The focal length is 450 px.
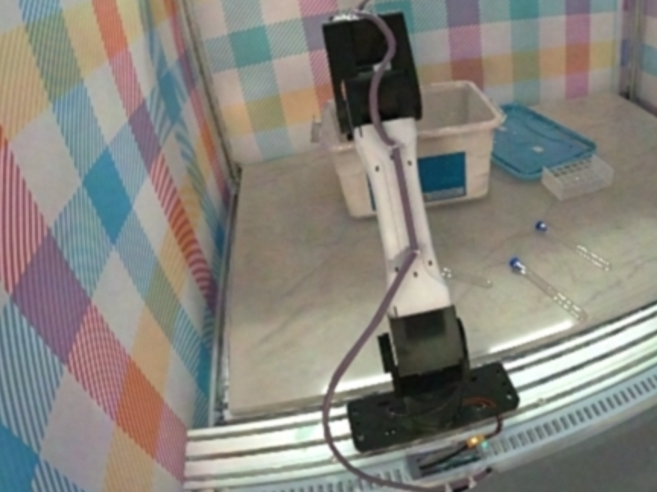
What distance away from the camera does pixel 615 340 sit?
0.527m

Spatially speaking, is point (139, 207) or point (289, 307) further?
point (289, 307)

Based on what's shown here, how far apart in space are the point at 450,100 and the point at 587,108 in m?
0.475

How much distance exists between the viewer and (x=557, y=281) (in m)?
0.636

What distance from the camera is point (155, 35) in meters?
0.716

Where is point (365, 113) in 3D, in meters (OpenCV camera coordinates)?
(0.037, -0.135, 0.446)

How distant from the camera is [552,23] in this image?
983 millimetres

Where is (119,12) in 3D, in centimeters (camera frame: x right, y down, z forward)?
(-31.8, -32.7, 55.5)

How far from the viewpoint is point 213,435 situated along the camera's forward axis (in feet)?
1.851

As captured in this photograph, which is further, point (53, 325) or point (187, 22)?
point (187, 22)

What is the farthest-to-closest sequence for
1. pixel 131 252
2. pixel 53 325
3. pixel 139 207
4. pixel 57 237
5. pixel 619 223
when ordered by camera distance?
pixel 619 223 → pixel 139 207 → pixel 131 252 → pixel 57 237 → pixel 53 325

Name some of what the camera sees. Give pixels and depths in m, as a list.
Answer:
- clear test tube rack [606,173]: 0.787 m

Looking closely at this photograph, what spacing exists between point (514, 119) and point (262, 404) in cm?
92.5

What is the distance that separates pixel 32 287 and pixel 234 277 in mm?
484

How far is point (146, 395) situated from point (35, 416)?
201 millimetres

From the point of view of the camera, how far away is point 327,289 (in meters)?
0.736

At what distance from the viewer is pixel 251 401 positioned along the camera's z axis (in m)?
0.590

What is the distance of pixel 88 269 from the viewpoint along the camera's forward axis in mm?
424
